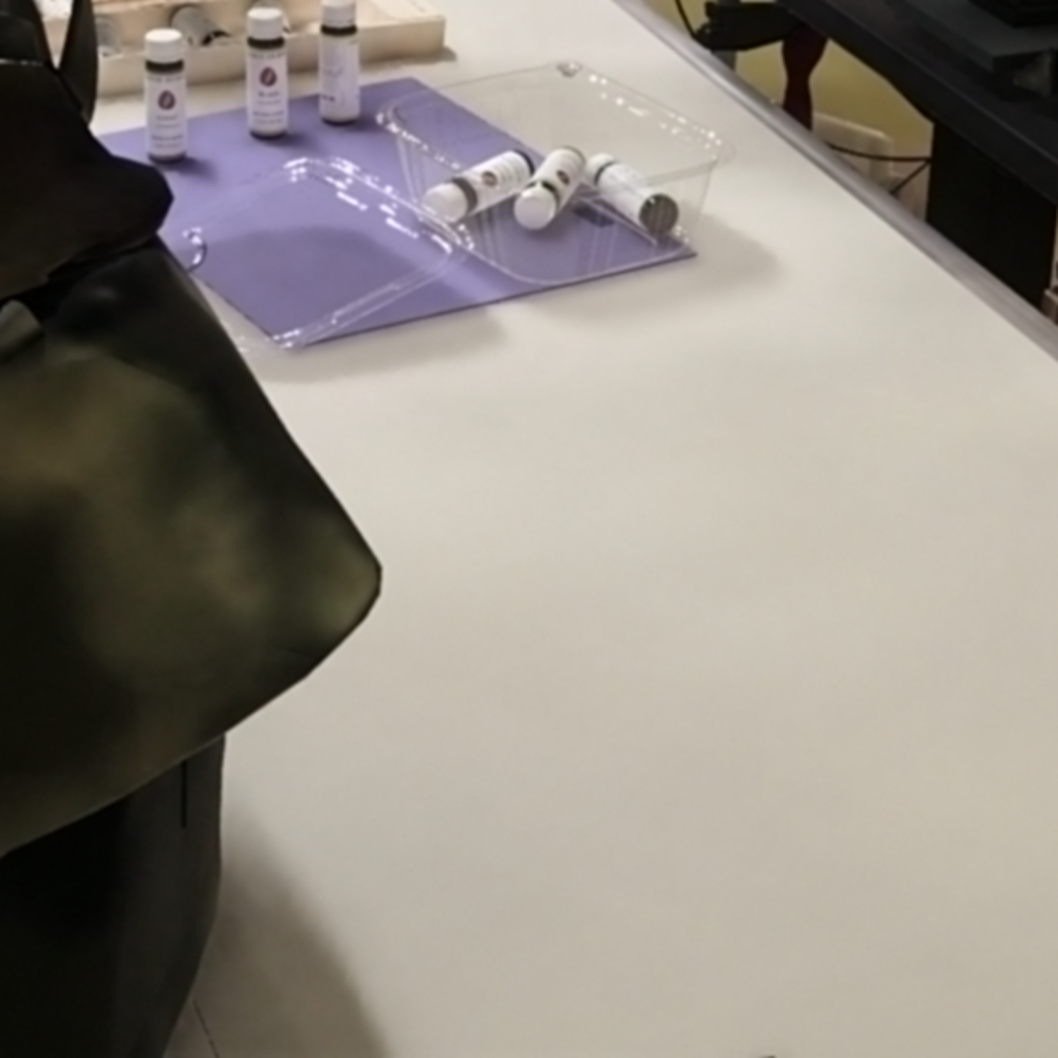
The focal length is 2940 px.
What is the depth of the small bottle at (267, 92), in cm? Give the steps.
True size ≈ 6.4 cm
Endpoints: (267, 38), (267, 140)
Size in pixels = 140 − 38 = 102 px
Depth = focal length × true size ÷ size in pixels = 2940 × 6.4 ÷ 102 = 184.5 cm
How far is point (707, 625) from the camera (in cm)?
127.6
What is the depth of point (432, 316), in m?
1.561
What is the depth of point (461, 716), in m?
1.202
